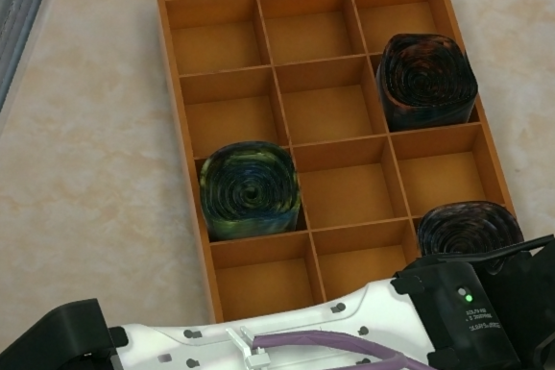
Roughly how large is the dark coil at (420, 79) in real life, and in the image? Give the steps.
True size ≈ 8.4 cm
Opposite edges: (377, 85), (474, 73)
Apparent size = sqrt((474 - 377)^2 + (85 - 73)^2) = 98 px
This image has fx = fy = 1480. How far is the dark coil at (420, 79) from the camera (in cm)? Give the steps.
Depth = focal length * true size / apparent size = 1480 * 8.4 / 98 = 126.9 cm
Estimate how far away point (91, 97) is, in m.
1.341
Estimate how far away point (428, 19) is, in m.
1.407
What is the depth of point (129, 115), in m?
1.334
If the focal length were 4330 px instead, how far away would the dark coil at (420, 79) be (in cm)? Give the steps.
Depth = focal length * true size / apparent size = 4330 * 8.4 / 98 = 371.1 cm
